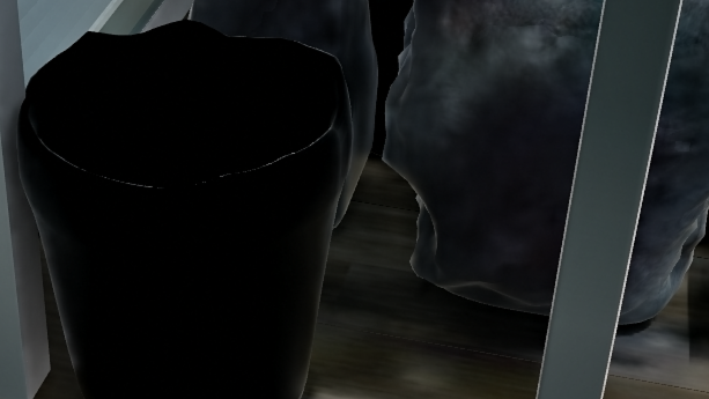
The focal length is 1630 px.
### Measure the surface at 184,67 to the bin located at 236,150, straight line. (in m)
Measured in 3D, the distance from the surface at 184,67 to the bin located at 236,150 is 0.08 metres.

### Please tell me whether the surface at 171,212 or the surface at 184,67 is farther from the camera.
Ranking the surface at 171,212 and the surface at 184,67 by depth, the farther comes out as the surface at 184,67.

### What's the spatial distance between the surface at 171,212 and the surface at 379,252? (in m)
The distance from the surface at 171,212 to the surface at 379,252 is 0.44 metres.

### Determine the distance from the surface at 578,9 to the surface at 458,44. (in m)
Measured in 3D, the distance from the surface at 578,9 to the surface at 458,44 is 0.10 metres.

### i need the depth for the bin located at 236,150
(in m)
The estimated depth of the bin located at 236,150 from the camera is 1.36 metres.

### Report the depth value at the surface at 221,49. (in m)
Relative to the camera, the surface at 221,49 sits at a depth of 1.32 metres.

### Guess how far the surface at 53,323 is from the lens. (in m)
The z-distance from the camera to the surface at 53,323 is 1.44 metres.

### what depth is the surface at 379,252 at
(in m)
The distance between the lens and the surface at 379,252 is 1.55 metres.

